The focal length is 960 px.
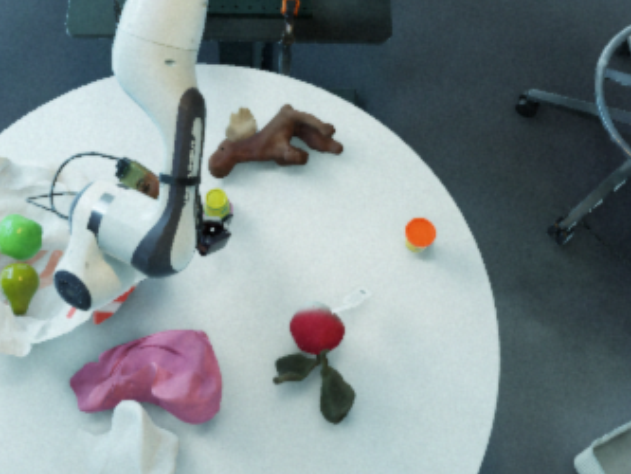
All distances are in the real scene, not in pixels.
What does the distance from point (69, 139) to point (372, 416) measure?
2.344 feet

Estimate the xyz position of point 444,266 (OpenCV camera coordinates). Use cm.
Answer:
(21.8, 4.9, 165.3)

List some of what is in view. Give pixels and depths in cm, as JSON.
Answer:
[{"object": "brown toy", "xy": [279, 148], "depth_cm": 165.6}, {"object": "plush radish", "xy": [311, 319], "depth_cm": 150.6}]

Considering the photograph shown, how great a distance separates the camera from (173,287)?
1613 mm

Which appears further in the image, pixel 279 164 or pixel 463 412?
pixel 279 164

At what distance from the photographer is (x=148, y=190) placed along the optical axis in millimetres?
1414

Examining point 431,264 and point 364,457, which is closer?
point 364,457

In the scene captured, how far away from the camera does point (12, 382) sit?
154.2cm

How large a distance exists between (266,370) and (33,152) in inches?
22.39

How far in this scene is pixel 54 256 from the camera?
1.599 m

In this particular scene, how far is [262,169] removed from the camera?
5.575 ft

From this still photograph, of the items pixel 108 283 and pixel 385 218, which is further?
pixel 385 218

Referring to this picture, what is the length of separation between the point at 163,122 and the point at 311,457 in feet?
1.975

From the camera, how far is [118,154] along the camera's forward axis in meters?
1.694

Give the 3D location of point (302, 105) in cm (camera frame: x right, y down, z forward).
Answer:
(-2.4, -24.1, 175.0)

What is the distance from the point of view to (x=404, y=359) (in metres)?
1.592

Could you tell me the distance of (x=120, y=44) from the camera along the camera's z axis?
122.6cm

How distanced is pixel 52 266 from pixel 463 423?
2.354 feet
